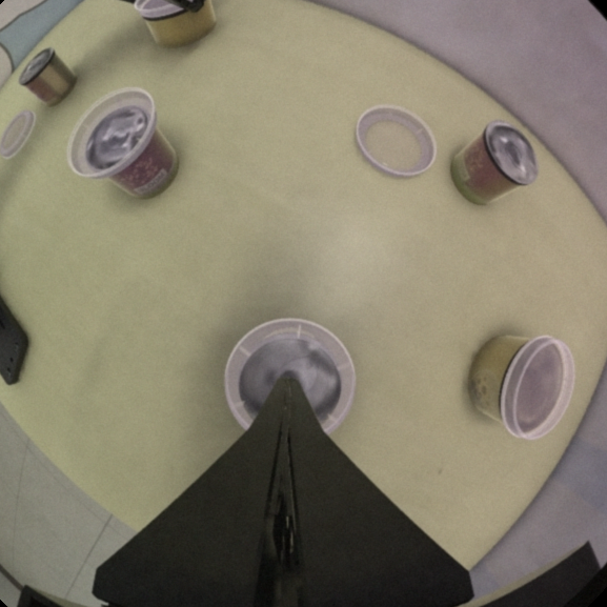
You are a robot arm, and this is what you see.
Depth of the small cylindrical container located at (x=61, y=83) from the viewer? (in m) 0.185
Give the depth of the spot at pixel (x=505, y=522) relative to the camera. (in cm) 22.5
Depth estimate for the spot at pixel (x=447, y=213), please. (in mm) 222
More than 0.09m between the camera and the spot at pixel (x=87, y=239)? yes
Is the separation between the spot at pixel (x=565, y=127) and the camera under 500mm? yes
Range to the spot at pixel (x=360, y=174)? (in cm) 21.9
